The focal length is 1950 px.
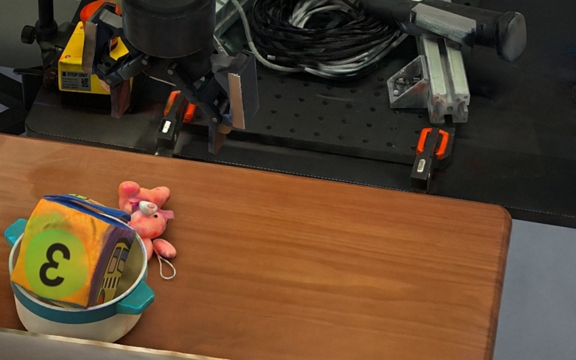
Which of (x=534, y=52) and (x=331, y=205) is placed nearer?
(x=331, y=205)

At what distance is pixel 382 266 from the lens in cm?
183.2

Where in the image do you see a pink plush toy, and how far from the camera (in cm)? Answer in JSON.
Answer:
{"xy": [140, 209], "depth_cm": 183.5}

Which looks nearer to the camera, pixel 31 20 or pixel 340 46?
pixel 340 46

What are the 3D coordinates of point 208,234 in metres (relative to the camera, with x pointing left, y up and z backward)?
(0.076, -0.052, -1.857)

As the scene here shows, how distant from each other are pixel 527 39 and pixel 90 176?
544 millimetres

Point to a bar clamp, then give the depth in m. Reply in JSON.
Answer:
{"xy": [423, 158], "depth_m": 1.943}

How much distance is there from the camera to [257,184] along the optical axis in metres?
1.91

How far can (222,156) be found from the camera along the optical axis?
200.5 centimetres

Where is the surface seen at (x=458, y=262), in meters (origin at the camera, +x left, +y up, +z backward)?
(-0.160, -0.078, -1.838)

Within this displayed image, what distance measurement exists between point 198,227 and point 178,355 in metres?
0.35

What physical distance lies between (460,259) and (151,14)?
46.8 centimetres

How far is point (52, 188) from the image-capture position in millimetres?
1898

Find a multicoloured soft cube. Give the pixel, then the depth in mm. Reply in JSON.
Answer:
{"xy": [62, 232], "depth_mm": 1698}

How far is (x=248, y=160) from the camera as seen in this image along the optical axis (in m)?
2.00

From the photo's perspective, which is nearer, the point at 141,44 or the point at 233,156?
the point at 141,44

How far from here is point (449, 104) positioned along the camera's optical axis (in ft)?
6.62

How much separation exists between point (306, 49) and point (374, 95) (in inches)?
3.79

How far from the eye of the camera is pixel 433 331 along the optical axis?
1.77 m

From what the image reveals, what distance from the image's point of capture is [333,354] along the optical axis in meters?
1.75
